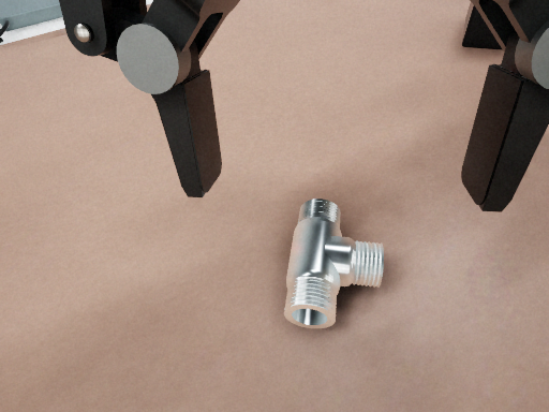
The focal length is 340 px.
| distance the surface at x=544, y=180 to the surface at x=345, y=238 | 13.1 cm |
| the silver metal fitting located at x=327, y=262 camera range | 14.0 cm |
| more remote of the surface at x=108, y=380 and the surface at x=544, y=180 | the surface at x=544, y=180 |
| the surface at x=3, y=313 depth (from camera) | 16.1 cm |
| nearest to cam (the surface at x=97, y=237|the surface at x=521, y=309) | the surface at x=521, y=309 |
